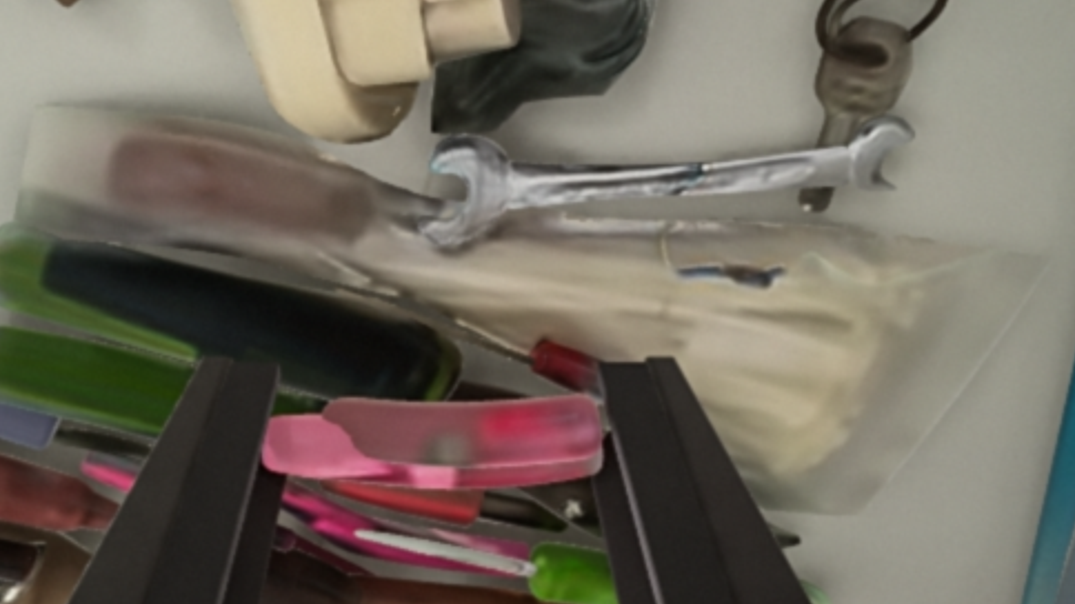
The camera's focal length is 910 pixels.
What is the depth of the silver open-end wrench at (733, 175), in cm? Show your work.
True span ≈ 9.8 cm
Edges: (469, 188), (879, 169)
Span in pixels = sqrt((879 - 469)^2 + (188 - 169)^2) = 410 px
Distance from the camera = focal length * true span / span in pixels = 910 * 9.8 / 410 = 21.8 cm
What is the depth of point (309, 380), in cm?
21.9
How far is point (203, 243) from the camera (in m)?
0.20
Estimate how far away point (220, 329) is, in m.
0.21
